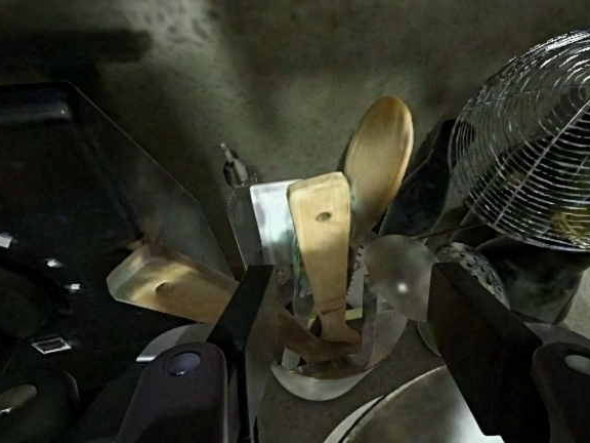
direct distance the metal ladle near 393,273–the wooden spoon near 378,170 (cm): 5.8
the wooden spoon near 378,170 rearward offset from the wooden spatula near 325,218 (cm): 3.2
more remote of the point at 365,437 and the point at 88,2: point at 88,2
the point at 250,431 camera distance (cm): 6.1
